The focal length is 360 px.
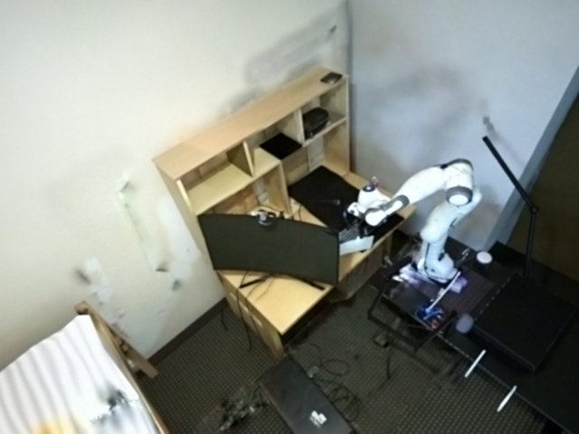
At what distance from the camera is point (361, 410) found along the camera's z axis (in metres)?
2.289

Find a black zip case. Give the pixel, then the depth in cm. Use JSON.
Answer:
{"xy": [311, 117], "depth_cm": 219.0}

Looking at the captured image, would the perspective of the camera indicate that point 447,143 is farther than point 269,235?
Yes

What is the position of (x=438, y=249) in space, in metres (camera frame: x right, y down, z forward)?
(0.775, 0.167, 1.864)

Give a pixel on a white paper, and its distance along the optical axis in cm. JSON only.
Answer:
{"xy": [361, 246], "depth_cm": 211.1}

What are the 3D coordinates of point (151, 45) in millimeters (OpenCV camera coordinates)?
(-619, -769, 1606)

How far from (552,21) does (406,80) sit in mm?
822

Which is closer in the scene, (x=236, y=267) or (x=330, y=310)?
(x=236, y=267)

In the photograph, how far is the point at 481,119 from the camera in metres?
2.069

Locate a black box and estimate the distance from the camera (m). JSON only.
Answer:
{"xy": [507, 361], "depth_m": 1.634}

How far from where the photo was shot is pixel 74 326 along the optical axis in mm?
1681

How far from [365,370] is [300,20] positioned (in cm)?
227.9

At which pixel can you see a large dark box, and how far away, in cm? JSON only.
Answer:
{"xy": [531, 307], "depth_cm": 169.2}

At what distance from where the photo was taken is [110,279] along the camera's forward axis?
2.052 metres

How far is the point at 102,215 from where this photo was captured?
1832mm

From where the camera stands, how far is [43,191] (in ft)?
5.213

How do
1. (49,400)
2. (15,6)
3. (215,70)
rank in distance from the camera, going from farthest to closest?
(215,70) → (49,400) → (15,6)

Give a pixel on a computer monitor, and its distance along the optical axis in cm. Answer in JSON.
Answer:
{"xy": [278, 250], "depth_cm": 186.9}

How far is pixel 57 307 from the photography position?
6.253 feet

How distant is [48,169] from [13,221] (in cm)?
27.7

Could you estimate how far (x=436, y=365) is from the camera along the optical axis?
2415 mm

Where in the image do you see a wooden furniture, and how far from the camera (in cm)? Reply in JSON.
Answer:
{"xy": [367, 266], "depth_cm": 280.1}

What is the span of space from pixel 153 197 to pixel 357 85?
5.385ft
